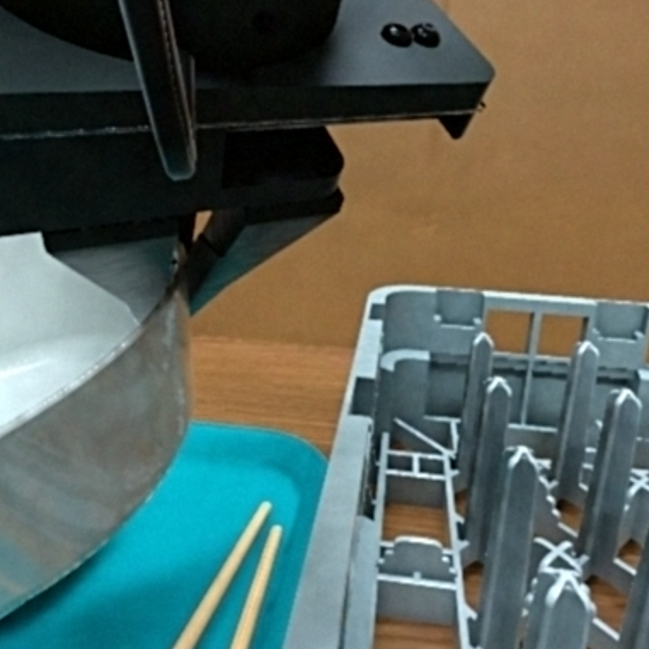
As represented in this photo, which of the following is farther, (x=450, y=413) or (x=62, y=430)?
(x=450, y=413)

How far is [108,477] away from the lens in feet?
0.375

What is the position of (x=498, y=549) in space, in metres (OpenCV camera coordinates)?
(0.060, 0.075, 0.189)

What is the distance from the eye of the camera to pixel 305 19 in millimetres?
74

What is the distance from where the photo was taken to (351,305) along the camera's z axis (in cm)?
48.7

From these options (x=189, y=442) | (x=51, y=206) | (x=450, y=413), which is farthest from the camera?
(x=450, y=413)

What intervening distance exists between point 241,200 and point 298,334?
416mm

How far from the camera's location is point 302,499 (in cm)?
29.8

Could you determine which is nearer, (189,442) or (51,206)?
(51,206)

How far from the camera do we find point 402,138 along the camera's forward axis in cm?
42.7

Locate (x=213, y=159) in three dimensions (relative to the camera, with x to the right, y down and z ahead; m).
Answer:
(-0.017, -0.026, 0.081)

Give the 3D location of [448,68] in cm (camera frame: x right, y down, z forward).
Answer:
(2.2, -4.5, 8.7)

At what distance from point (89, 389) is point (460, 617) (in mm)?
180

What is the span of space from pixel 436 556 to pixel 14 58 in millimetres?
227

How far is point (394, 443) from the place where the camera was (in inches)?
14.13

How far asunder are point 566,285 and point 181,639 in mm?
380

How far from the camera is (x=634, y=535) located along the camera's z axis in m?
0.272

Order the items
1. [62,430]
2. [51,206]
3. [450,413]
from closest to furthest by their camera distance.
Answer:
[51,206]
[62,430]
[450,413]

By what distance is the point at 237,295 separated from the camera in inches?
19.86

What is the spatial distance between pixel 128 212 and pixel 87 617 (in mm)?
208

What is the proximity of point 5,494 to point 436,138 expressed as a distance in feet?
1.319

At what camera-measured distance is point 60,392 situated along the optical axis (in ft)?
0.313
